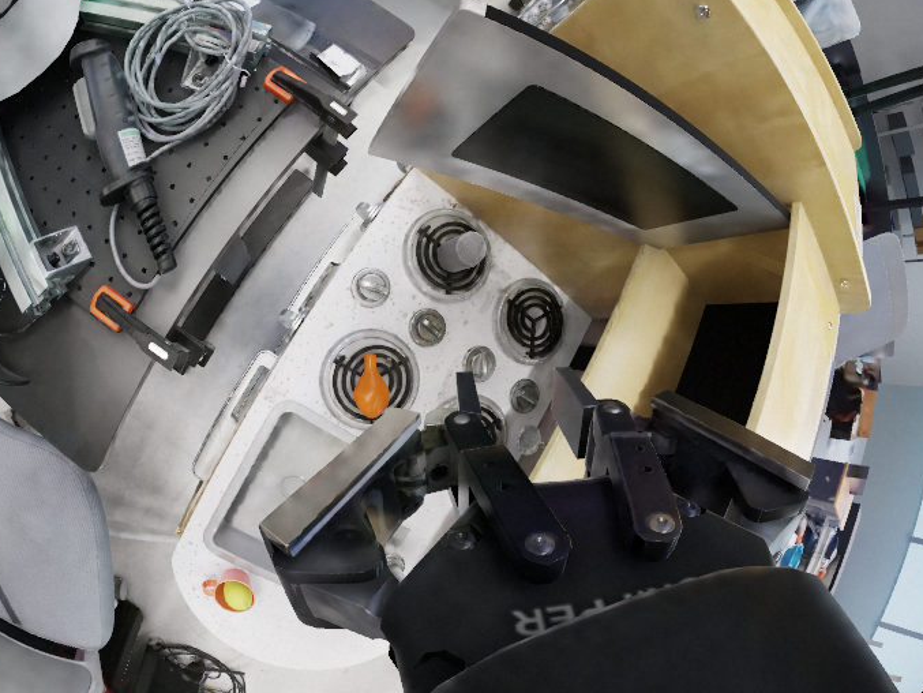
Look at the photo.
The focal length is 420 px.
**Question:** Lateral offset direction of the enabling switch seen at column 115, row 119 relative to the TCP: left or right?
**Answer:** Easy: left.

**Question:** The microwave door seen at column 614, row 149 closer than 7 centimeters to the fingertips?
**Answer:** no

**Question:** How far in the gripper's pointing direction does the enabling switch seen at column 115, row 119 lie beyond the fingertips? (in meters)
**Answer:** Approximately 0.146 meters.

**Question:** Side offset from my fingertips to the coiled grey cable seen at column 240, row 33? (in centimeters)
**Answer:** My estimate is 20.8 centimeters left.

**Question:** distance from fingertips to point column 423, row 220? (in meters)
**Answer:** Point column 423, row 220 is 0.423 meters away.

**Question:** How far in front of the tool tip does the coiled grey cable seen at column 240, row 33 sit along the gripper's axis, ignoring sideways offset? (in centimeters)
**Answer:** I'd say 19.7 centimeters.

